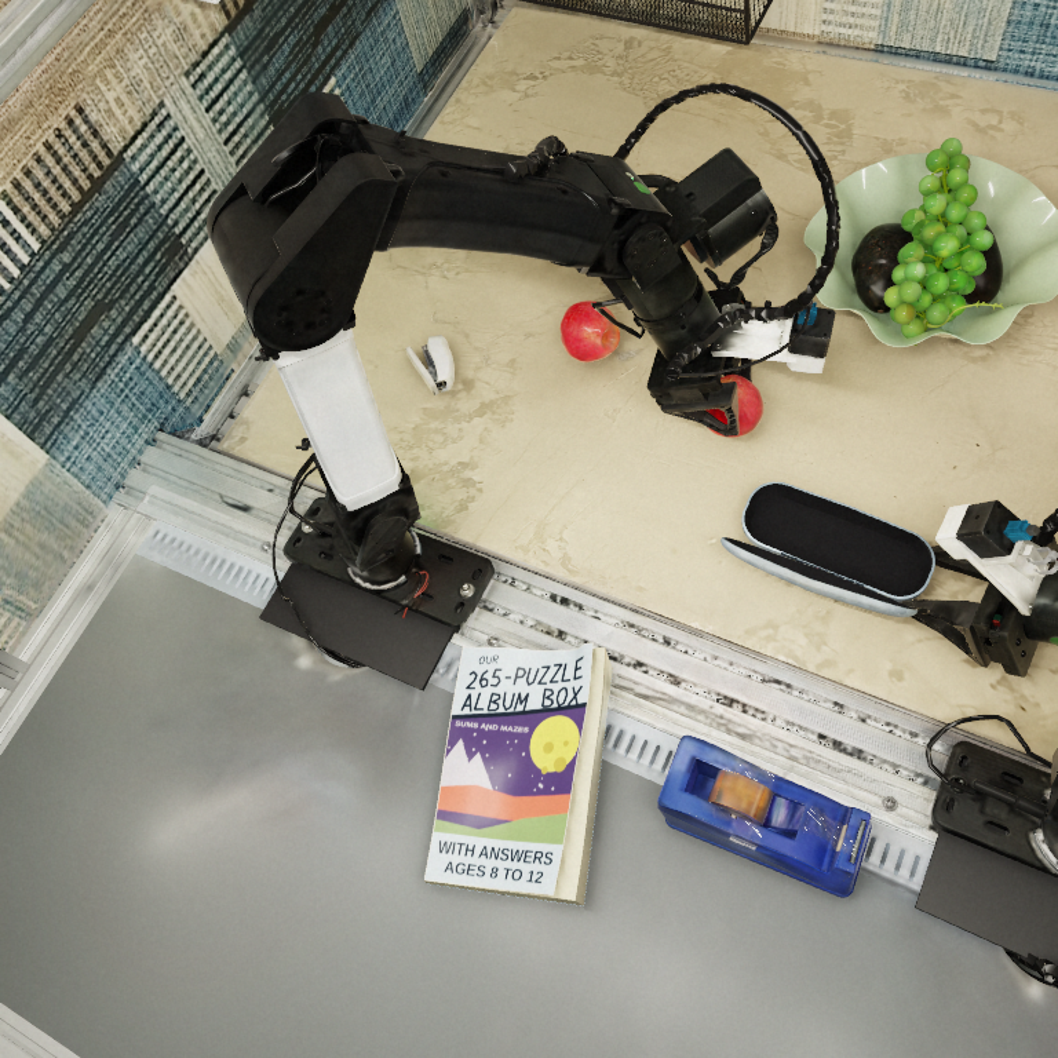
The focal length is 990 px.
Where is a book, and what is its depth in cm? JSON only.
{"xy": [543, 700], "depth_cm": 82.5}
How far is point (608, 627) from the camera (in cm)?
87.5
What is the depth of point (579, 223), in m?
0.66
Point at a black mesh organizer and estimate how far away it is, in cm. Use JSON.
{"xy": [690, 22], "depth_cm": 108.0}
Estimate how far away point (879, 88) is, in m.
1.09
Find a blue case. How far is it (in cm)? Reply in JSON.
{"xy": [858, 559], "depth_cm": 85.1}
